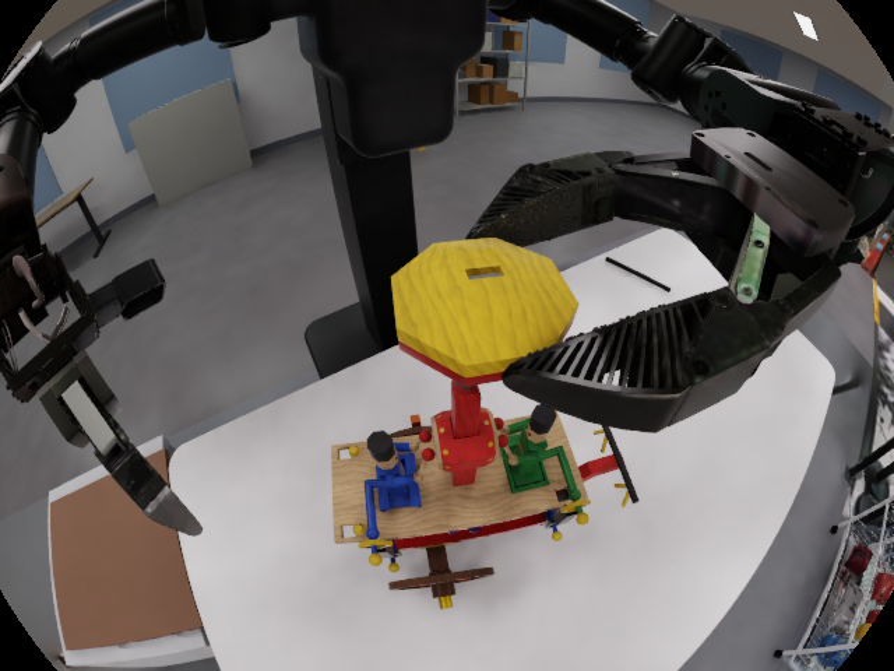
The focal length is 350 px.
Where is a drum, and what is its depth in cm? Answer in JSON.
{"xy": [458, 449], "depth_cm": 18.5}
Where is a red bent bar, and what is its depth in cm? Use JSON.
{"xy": [615, 459], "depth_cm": 31.6}
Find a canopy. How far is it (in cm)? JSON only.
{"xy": [497, 313], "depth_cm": 10.5}
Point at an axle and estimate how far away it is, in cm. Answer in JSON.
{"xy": [437, 569], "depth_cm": 27.8}
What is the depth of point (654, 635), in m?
0.246
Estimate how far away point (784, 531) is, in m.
0.835
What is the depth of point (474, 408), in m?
0.165
